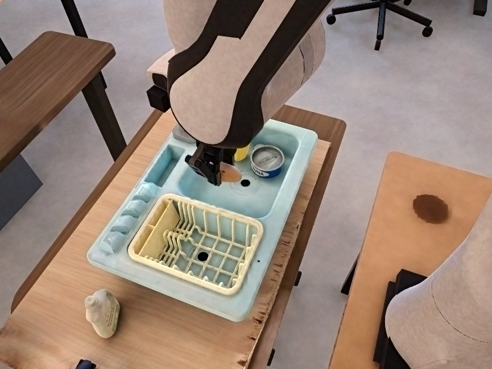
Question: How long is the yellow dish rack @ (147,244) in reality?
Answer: 18.3 centimetres

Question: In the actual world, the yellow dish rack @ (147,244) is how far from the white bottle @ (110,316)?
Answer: 12.0 centimetres

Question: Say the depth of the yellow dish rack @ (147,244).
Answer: 57.4 centimetres

